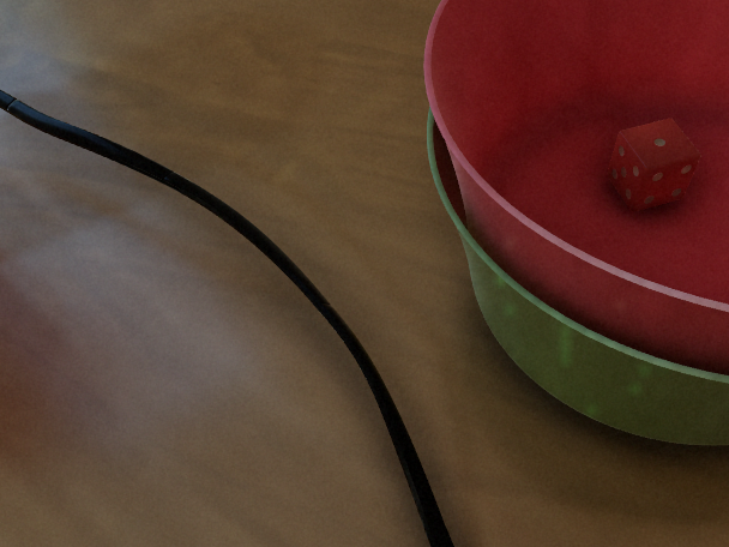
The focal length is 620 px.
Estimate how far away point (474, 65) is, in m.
0.140
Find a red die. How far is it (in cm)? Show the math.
Location: (644, 160)
Opposite edges: (608, 176), (698, 151)
Span in the image = √((698 − 608)² + (176 − 151)²) = 93 px
True span ≈ 2.2 cm
Depth = focal length × true span / span in the image = 620 × 2.2 / 93 = 14.7 cm
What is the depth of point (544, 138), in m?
0.169
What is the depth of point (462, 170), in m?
0.105
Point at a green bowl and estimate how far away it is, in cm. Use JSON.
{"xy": [564, 367], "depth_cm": 12.1}
